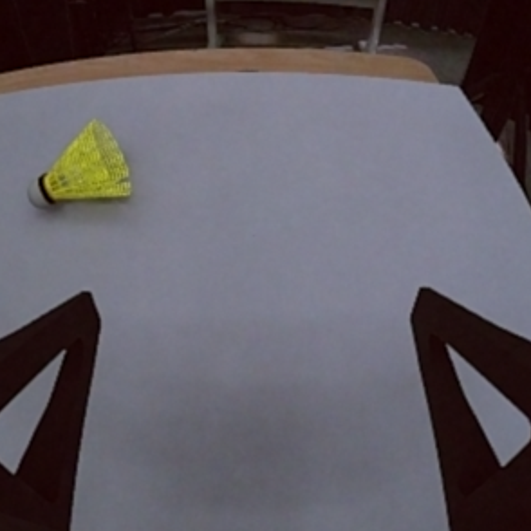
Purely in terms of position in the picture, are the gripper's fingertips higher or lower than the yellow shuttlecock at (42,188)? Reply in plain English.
In the picture, the gripper's fingertips appear lower than the yellow shuttlecock at (42,188).

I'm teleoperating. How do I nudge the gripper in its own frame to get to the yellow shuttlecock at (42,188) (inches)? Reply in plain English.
You'd move 6.2 inches to the left, 1.1 inches down and 5.8 inches forward.

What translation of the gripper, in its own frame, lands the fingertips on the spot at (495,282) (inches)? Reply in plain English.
In the end effector's own frame, reaching the spot at (495,282) takes a move of 6.9 inches to the right, 3.2 inches down and 3.8 inches forward.

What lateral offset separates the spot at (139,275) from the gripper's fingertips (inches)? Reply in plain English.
Looks like 3.0 inches to the left.

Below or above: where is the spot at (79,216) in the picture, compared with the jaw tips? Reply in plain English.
In the picture, the spot at (79,216) is above the jaw tips.

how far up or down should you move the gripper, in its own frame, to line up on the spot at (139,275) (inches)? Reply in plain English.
The gripper's vertical error to the spot at (139,275), expressed in its own frame, is 2.9 inches down.

